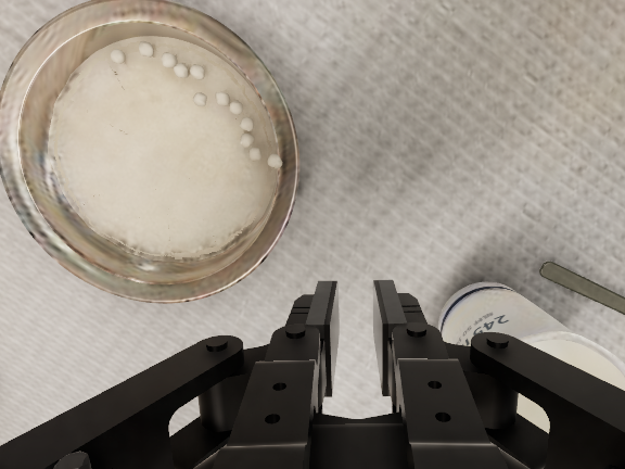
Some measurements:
When the point at (112, 312) and the steel bowl at (79, 40) are compared by camera distance, the farther is the point at (112, 312).
distance from the steel bowl at (79, 40) to the point at (112, 312) is roughly 148 millimeters
Along the camera's viewing axis, the point at (94, 62) is 213 millimeters out.
Along the camera's viewing axis, the point at (3, 48) is 236 millimeters out.
In camera coordinates, the point at (528, 328) has a depth of 180 millimeters.
